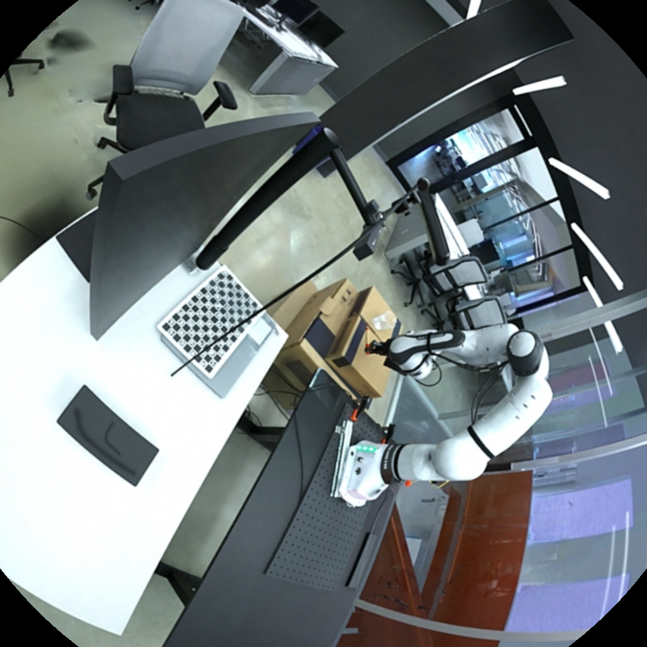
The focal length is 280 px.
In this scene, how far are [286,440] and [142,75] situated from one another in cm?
173.3

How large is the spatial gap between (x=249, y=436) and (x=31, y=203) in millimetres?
1839

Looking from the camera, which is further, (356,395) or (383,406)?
(383,406)

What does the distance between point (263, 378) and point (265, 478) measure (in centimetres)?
96.0

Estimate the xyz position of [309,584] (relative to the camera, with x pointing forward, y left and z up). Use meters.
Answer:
(0.578, 0.041, -0.779)

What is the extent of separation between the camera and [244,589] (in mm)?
464

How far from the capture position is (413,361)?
0.854m

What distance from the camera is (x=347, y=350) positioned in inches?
46.16

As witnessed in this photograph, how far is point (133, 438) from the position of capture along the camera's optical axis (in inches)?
17.67

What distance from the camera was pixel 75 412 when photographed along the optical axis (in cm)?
37.5

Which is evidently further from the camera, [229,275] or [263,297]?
[263,297]

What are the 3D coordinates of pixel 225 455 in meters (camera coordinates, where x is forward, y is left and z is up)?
(1.327, 0.528, -0.709)

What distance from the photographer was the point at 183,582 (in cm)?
75.9

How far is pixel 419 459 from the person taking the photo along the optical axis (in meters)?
0.668

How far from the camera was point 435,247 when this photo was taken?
1.577 ft

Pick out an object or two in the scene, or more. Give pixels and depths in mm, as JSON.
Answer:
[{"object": "screen", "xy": [172, 223], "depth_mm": 353}, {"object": "office chair", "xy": [202, 36], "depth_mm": 744}, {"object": "flat grey slab", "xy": [220, 383], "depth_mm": 708}]

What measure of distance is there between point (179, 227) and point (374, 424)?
926 mm

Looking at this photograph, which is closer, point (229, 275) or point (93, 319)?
point (93, 319)
